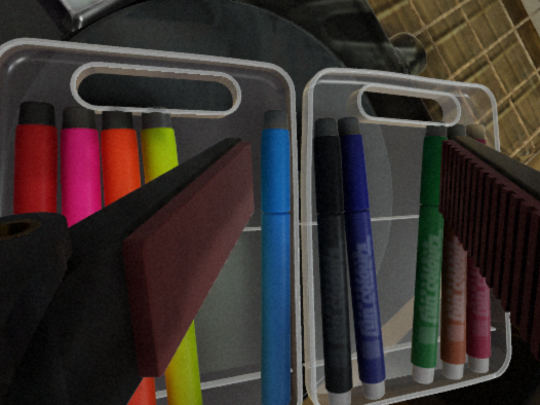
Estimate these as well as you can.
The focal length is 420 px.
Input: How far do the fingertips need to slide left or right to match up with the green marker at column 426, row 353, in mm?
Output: right 38 mm
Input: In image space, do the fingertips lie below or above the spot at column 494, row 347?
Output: above
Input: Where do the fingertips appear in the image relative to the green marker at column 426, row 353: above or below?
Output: above
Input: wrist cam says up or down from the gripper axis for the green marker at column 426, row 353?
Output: down
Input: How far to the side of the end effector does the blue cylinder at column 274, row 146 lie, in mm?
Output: left 27 mm
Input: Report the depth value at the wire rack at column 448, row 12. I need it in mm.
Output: 276 mm
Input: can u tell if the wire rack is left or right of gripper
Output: right
